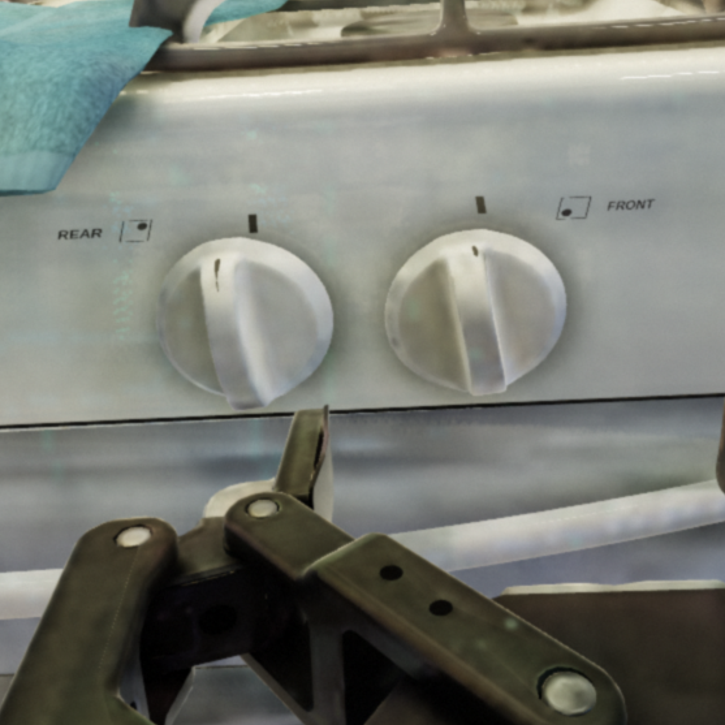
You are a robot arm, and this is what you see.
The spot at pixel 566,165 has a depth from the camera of 22.7 centimetres.
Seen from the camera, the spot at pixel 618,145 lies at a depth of 22.3 centimetres.
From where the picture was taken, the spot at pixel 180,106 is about 22.9 centimetres away.
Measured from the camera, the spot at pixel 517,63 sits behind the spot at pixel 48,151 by 5.0 centimetres.
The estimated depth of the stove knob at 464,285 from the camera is 21.3 centimetres.
